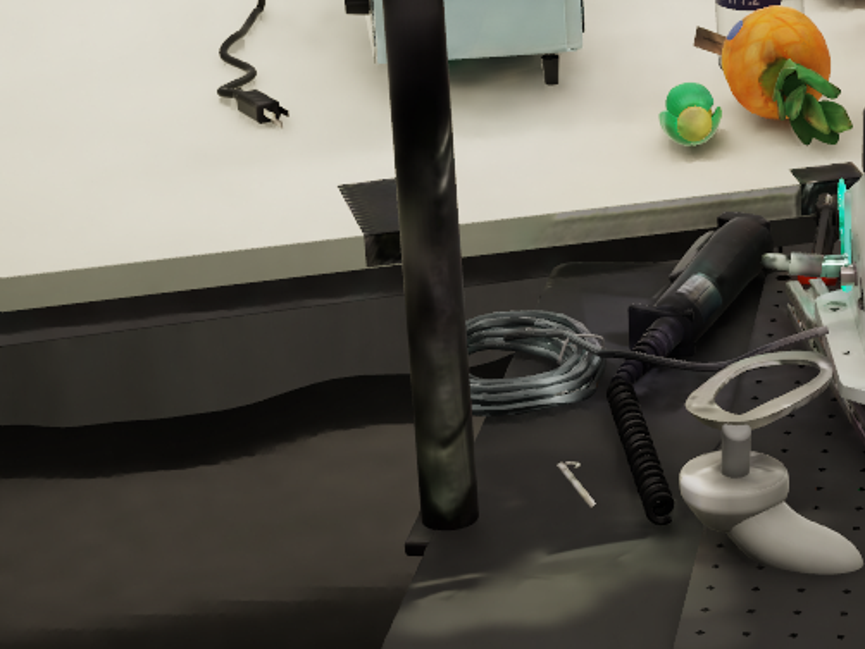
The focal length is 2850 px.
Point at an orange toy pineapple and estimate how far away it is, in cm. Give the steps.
Position in the image: (764, 52)
Edge pixels: (742, 104), (825, 38)
Size in pixels = sqrt((825 - 742)^2 + (104 - 38)^2) = 106 px
Physical size ≈ 8.3 cm
Distance from the camera = focal length * physical size / size in pixels = 2850 * 8.3 / 106 = 223.2 cm
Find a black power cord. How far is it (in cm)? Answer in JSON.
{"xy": [262, 109], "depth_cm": 230.0}
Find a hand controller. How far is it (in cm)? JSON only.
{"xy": [736, 491], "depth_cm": 160.4}
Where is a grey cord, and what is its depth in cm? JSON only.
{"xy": [648, 360], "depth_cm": 184.9}
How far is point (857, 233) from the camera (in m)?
1.80
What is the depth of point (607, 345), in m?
1.95
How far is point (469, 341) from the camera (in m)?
1.94
